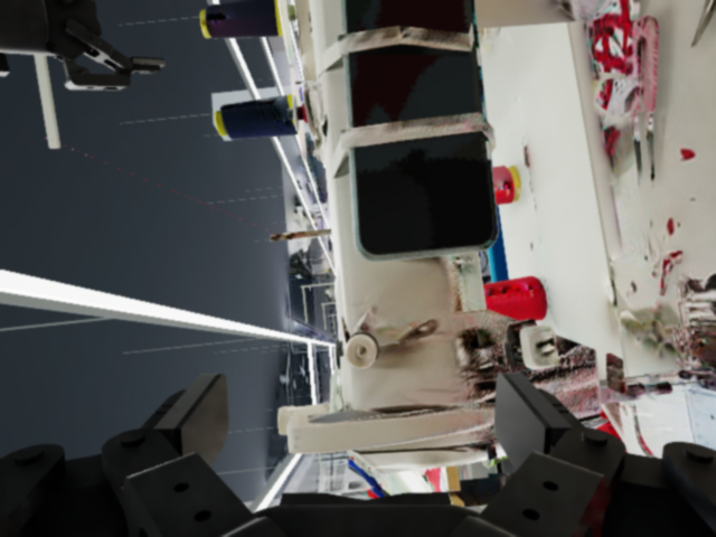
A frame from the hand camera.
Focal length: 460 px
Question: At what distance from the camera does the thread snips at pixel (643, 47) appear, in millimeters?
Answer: 285 millimeters.

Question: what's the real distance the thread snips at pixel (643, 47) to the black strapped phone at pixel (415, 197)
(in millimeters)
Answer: 191 millimeters.

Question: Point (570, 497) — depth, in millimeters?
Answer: 74 millimeters.

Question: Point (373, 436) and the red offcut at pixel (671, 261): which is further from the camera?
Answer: The red offcut at pixel (671, 261).

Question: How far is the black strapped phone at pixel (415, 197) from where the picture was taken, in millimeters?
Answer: 224 millimeters.

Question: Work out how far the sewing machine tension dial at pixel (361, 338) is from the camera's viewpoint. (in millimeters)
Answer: 217 millimeters.

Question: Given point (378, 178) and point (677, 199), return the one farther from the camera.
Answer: Point (677, 199).

